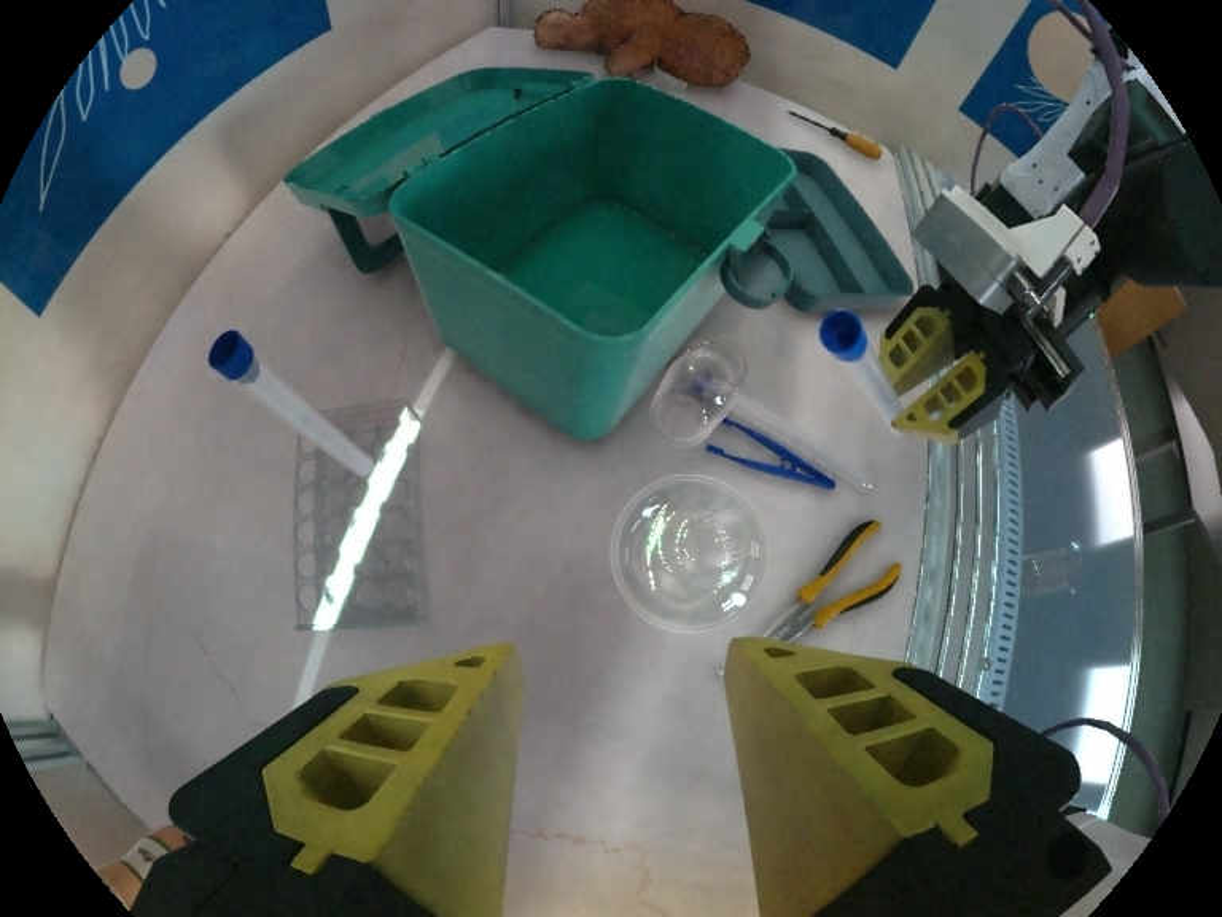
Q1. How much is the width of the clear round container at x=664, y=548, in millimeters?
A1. 85 mm

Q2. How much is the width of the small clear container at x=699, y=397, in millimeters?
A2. 43 mm

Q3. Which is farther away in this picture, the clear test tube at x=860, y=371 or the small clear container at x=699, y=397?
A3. the small clear container

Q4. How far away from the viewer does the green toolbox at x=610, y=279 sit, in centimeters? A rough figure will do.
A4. 33 cm

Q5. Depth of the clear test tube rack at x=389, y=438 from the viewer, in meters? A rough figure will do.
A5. 0.27 m

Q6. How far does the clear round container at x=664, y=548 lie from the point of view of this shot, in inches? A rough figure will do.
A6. 9 in

